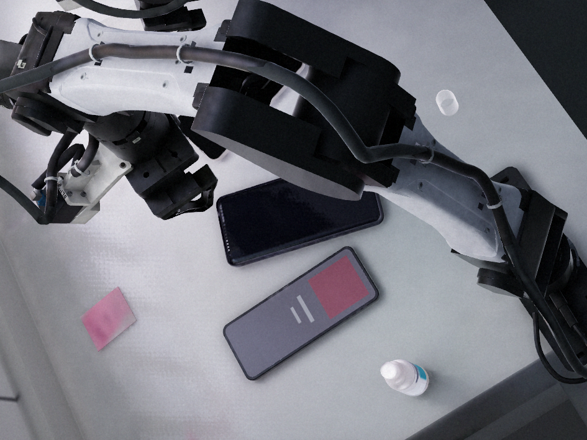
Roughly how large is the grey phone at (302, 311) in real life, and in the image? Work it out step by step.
Actual span ≈ 15.6 cm
Endpoints: (234, 356), (366, 270)
Apparent span = √((366 − 234)² + (356 − 270)²) = 158 px
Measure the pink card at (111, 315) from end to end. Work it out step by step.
Actual span ≈ 5.1 cm
Endpoints: (89, 334), (127, 303)
Apparent span = √((127 − 89)² + (334 − 303)²) = 49 px
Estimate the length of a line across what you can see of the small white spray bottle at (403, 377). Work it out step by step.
Actual span ≈ 2.7 cm
Endpoints: (398, 390), (410, 362)
Apparent span = √((410 − 398)² + (390 − 362)²) = 30 px
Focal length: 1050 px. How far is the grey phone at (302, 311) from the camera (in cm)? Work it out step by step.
Distance = focal length × actual span ÷ apparent span = 1050 × 15.6 ÷ 158 = 103.7 cm
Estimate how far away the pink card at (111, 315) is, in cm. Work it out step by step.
Distance = focal length × actual span ÷ apparent span = 1050 × 5.1 ÷ 49 = 109.3 cm
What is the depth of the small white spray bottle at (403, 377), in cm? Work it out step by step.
Distance = focal length × actual span ÷ apparent span = 1050 × 2.7 ÷ 30 = 94.5 cm
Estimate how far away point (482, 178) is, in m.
0.788
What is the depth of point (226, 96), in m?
0.642
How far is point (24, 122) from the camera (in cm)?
79.7
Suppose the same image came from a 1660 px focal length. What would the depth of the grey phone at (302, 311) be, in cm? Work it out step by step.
Distance = focal length × actual span ÷ apparent span = 1660 × 15.6 ÷ 158 = 163.9 cm
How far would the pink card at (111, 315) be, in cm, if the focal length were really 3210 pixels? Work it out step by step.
Distance = focal length × actual span ÷ apparent span = 3210 × 5.1 ÷ 49 = 334.1 cm
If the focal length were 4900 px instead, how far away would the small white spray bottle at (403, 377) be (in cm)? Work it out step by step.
Distance = focal length × actual span ÷ apparent span = 4900 × 2.7 ÷ 30 = 441.0 cm
